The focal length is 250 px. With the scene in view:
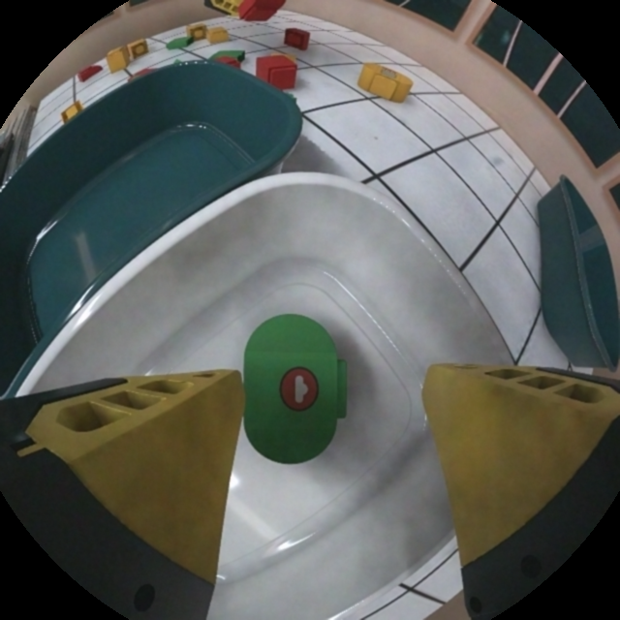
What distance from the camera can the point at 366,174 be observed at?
0.172 m

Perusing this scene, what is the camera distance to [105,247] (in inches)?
4.89

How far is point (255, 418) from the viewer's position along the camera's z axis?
0.296 feet

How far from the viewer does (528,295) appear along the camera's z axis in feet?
0.586

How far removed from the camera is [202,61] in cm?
10.0

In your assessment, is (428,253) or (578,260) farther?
(578,260)

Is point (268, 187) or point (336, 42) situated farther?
point (336, 42)

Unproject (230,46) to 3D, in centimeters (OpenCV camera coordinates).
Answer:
(-12.6, -41.5, 21.5)

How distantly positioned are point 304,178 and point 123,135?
179 millimetres

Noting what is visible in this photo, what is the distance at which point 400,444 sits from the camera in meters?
0.127

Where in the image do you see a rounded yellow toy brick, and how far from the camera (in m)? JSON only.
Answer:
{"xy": [398, 86], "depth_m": 0.190}

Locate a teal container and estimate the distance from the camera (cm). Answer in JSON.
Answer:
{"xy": [578, 254], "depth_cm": 12.4}

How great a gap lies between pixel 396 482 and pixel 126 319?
157mm

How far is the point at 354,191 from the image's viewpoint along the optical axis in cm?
8.6

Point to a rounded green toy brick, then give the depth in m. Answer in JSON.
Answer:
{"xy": [288, 405], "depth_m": 0.093}

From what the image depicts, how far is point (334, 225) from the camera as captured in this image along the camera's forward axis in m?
0.106

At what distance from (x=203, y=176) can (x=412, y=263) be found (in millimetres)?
148

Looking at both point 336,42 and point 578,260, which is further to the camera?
point 336,42

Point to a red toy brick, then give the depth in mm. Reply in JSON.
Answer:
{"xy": [295, 39], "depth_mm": 212}

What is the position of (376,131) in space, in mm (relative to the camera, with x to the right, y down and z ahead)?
(64, -173, 190)

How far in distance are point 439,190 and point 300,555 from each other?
0.293 m
